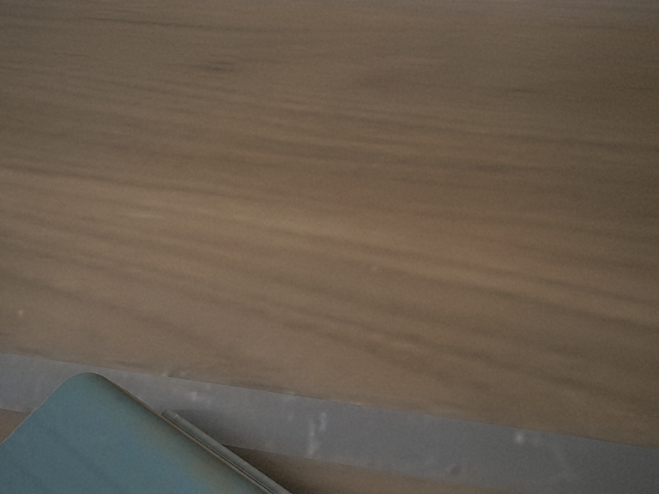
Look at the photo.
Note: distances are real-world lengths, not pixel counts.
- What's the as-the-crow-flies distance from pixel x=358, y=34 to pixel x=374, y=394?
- around 7.7 in
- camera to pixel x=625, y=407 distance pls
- around 8.7 in
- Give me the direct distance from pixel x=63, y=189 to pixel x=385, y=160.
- around 5.3 in
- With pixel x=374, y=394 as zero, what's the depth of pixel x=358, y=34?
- around 4.9 in
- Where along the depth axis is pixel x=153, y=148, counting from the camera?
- around 12.2 in
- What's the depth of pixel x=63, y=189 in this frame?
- around 11.8 in
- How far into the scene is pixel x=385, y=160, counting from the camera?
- around 11.7 in
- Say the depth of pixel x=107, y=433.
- around 6.9 in
